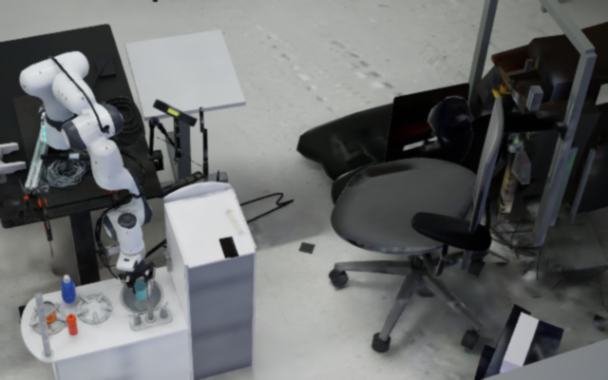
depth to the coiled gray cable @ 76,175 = 4.64 meters
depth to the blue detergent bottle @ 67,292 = 4.54 meters
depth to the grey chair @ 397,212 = 4.91 meters
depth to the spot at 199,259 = 4.29 meters
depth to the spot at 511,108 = 5.22 meters
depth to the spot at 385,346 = 5.02 meters
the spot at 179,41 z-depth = 5.29 meters
